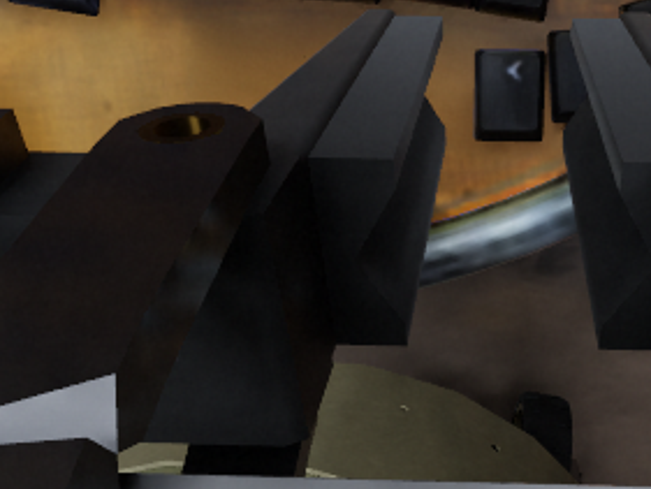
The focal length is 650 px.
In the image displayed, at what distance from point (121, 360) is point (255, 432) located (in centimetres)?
3.3

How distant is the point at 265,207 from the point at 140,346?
0.020 metres

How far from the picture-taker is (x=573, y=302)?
0.646 meters

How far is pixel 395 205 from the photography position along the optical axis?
7.8 centimetres

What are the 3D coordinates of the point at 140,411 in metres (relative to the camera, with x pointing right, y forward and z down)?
(-0.008, 0.031, 0.007)

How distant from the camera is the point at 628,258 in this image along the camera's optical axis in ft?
0.206

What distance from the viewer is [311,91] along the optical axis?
0.072 m

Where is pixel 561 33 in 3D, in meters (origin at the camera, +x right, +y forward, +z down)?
(0.045, 0.119, -0.041)

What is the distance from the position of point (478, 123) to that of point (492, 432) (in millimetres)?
384

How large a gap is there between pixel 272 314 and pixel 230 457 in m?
0.016

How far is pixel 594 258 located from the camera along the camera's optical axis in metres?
0.071

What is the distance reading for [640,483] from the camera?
0.659 metres

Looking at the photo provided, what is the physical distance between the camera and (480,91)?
0.408ft

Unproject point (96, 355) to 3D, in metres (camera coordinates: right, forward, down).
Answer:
(-0.009, 0.030, 0.005)

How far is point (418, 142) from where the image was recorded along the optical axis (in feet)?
0.313

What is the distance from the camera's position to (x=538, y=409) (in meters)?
0.567

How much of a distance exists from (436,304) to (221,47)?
22.54 inches
